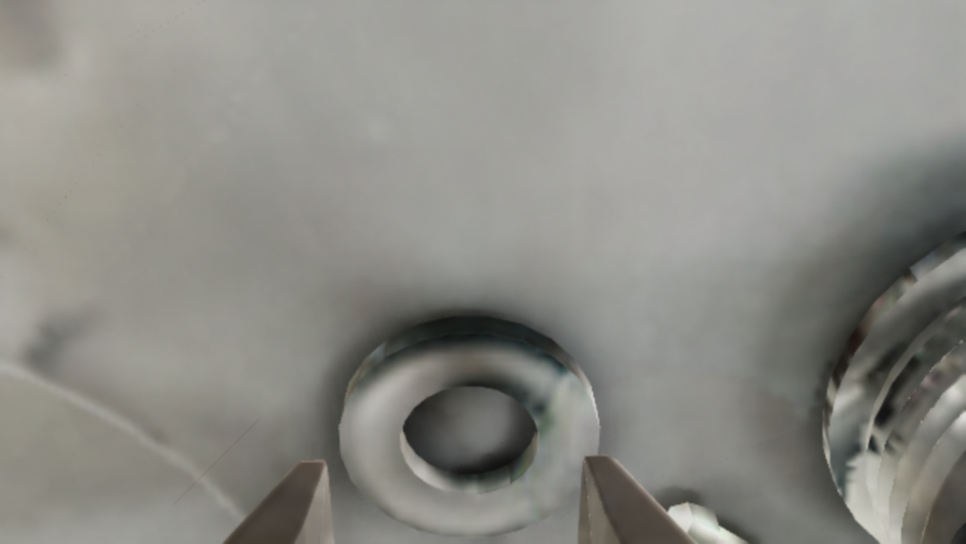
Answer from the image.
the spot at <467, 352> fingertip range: 0.018 m
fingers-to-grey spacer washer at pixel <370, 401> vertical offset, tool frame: up: 0.002 m
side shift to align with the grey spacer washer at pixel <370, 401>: left: 0.010 m
